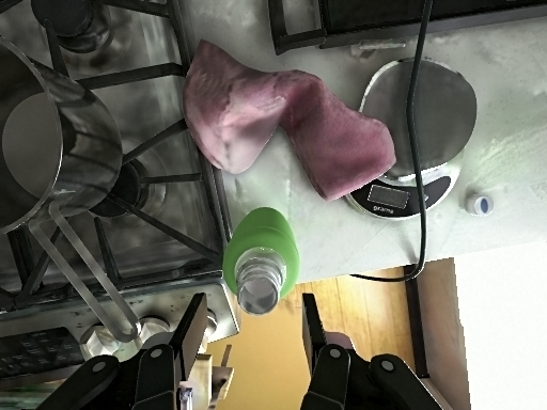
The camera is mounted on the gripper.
From the viewpoint of this photo, the white bottle cap located at [473, 201] is 33.7 cm away.
The steel pot located at [57, 164] and the green bottle located at [250, 263] sit about 17.4 cm from each other.
The green bottle located at [250, 263] is at a depth of 17.2 cm.
The estimated distance from the white bottle cap located at [473, 201] to the spot at [107, 214] is 51.0 cm.
The pink cloth located at [221, 121] lies at roughly 26.7 cm from the camera.
The spot at [69, 408] appears at a camera distance of 7.6 cm.
